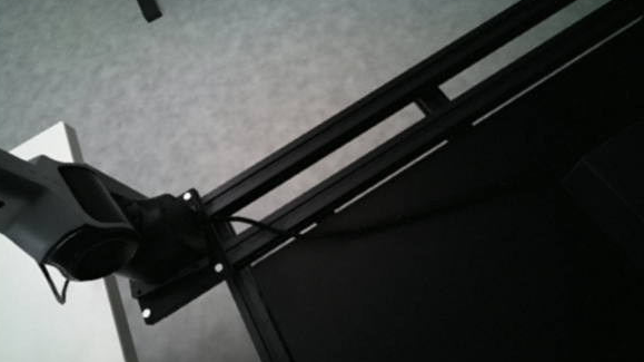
3D distance between the surface at <357, 28> and the surface at <238, 79>: 0.50 m.
the surface at <259, 145> depth estimate: 1.44 m.
the surface at <357, 28> depth estimate: 1.54 m.
